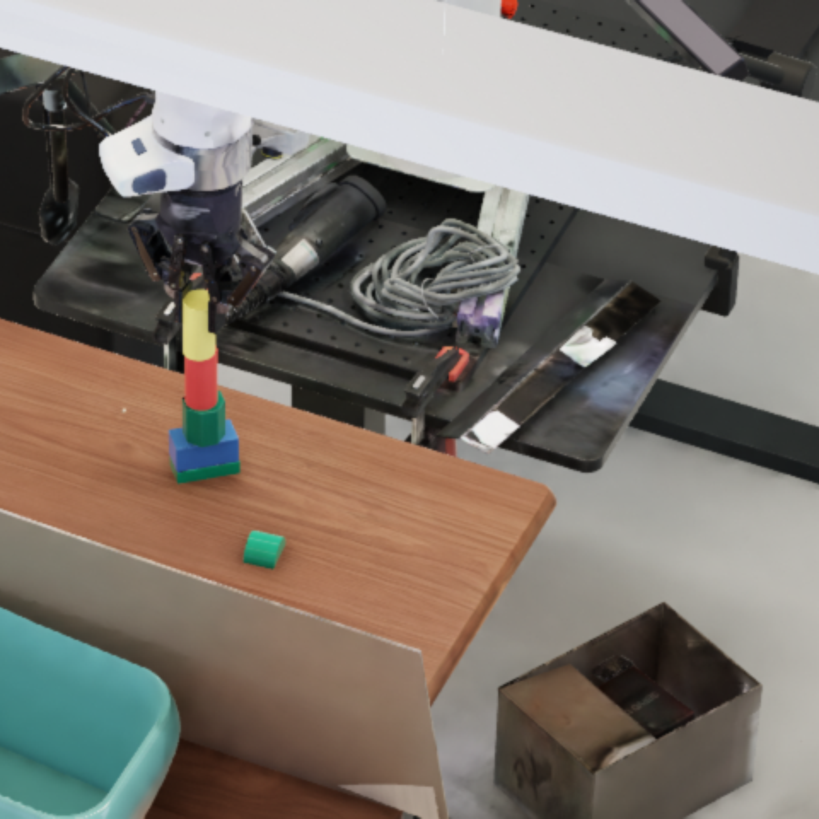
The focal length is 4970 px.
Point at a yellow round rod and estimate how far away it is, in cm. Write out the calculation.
Pixel: (198, 316)
Edges: (198, 290), (198, 361)
Apparent size = 361 - 290 = 71 px
Physical size ≈ 6.7 cm
Depth = focal length · physical size / apparent size = 4970 · 6.7 / 71 = 469.0 cm
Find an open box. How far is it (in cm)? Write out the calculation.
Pixel: (632, 777)
Edges: (506, 796), (746, 672)
Apparent size = √((746 - 506)² + (796 - 672)²) = 270 px
Physical size ≈ 28.8 cm
Depth = focal length · physical size / apparent size = 4970 · 28.8 / 270 = 530.1 cm
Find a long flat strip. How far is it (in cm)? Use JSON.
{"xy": [555, 365], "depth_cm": 476.7}
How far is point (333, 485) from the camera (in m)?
4.600
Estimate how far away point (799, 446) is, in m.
5.730
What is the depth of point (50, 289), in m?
4.888
